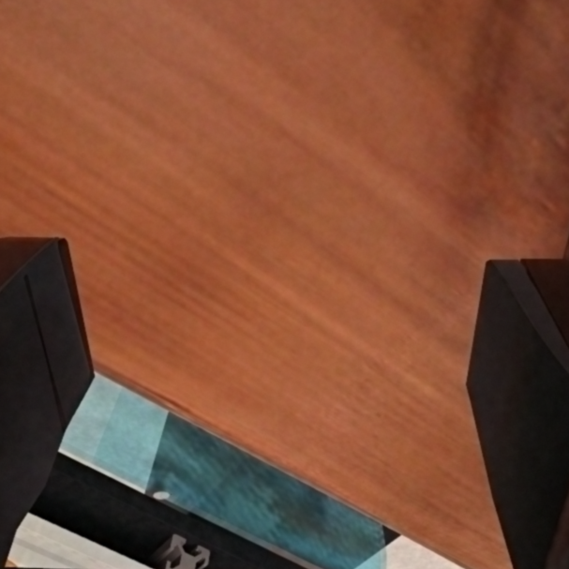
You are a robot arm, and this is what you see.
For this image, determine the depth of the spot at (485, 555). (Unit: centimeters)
21.6cm
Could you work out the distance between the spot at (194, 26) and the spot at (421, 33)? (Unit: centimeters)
4.8cm
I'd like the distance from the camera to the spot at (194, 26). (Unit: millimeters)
124mm
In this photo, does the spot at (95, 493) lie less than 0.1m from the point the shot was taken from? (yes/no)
No
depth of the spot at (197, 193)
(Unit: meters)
0.145m
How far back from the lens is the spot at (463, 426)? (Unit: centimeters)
18.3cm
